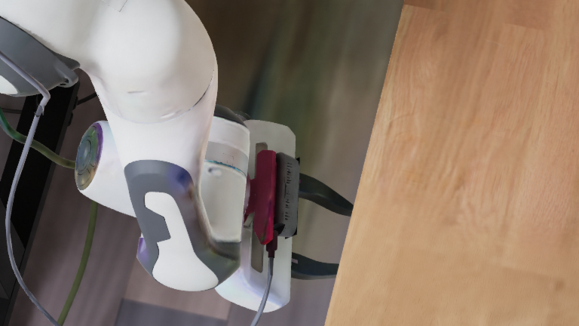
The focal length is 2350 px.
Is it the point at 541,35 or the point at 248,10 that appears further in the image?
the point at 248,10

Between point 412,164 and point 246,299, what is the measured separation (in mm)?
261

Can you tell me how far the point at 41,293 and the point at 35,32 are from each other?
136.6 cm

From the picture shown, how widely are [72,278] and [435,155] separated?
3.560 feet

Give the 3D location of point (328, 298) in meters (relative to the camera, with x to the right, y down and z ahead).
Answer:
(0.053, 0.185, 3.208)

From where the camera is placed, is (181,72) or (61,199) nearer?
(181,72)

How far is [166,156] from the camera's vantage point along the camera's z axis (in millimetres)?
2079

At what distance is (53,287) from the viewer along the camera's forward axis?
323.9cm

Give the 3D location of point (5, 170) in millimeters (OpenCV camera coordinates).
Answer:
(-389, 10, 3217)

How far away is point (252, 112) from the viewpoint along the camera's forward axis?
3.320m

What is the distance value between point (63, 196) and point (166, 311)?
0.746ft

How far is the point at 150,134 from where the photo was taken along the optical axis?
206.0 centimetres

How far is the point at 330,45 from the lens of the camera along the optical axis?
131.99 inches

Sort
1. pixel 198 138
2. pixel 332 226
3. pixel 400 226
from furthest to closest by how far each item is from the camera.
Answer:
pixel 332 226
pixel 400 226
pixel 198 138

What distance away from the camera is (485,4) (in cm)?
232.3

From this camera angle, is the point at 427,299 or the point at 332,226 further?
the point at 332,226

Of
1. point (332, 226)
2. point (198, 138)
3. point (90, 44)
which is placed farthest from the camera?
point (332, 226)

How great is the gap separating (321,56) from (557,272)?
46.53 inches

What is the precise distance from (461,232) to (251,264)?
10.66 inches

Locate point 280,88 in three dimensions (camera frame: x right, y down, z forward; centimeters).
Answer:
(-1.3, -10.5, 333.2)

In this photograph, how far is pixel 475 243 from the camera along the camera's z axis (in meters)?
2.228

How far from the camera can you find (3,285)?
309.8cm

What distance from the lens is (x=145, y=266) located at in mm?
2263
